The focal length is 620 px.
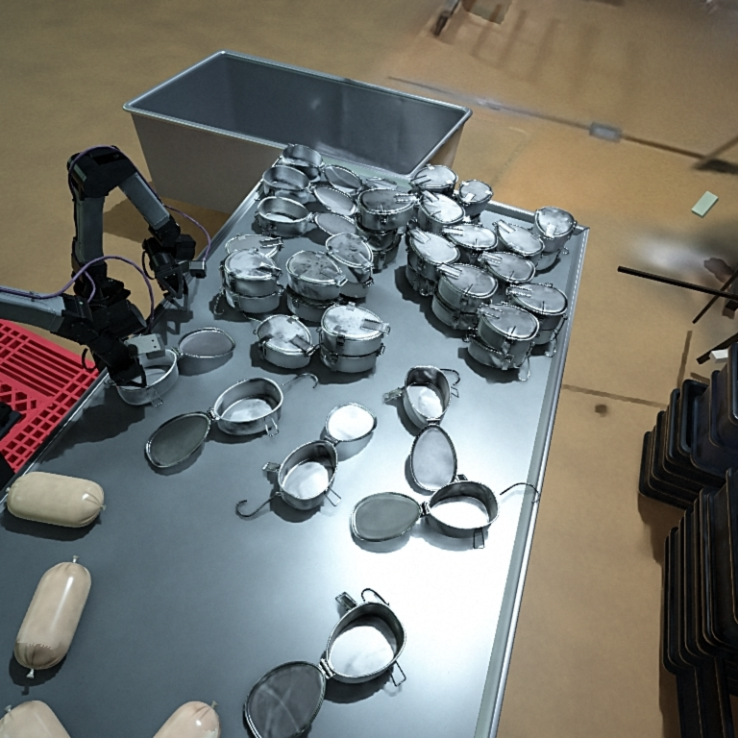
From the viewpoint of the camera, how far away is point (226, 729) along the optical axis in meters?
1.10

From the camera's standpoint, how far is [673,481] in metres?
2.27

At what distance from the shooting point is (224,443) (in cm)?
146.6

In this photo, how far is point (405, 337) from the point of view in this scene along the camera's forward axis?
68.57 inches

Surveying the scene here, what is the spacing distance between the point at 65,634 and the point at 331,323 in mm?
872

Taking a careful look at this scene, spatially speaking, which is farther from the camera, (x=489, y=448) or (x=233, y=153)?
(x=233, y=153)

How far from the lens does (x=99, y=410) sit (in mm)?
1498

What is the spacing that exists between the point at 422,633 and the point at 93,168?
1.21m

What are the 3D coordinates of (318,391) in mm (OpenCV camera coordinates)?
(-130, 58, 1591)

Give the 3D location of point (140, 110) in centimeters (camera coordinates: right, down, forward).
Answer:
(-95.1, -108.0, 257.5)

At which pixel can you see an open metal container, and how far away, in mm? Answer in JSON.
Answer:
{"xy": [300, 477], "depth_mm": 1422}

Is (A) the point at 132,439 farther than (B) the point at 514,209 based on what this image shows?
No

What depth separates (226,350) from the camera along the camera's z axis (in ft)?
5.33

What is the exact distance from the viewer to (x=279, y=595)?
49.41 inches

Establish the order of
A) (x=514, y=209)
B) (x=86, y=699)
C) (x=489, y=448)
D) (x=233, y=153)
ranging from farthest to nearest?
(x=233, y=153) → (x=514, y=209) → (x=489, y=448) → (x=86, y=699)

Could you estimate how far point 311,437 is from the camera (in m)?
1.50

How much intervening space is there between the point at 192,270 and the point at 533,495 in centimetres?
102.5

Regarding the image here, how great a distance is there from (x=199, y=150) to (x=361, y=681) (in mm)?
2251
